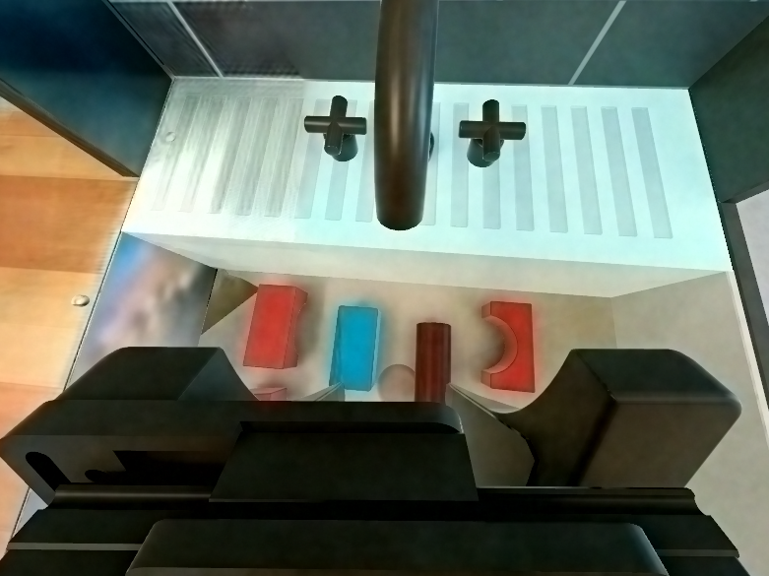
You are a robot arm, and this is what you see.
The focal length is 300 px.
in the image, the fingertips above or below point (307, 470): above
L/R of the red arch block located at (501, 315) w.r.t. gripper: right
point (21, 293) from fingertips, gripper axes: left by 212 millimeters, up by 36 millimeters, forward by 33 millimeters
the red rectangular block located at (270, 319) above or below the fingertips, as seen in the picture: above
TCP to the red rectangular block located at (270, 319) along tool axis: 69 millimeters
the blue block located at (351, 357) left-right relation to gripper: left
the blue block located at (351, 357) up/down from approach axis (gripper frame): down by 27 millimeters
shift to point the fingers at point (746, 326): right by 172 millimeters, up by 35 millimeters
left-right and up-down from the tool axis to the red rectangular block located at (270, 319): left by 92 millimeters, down by 10 millimeters
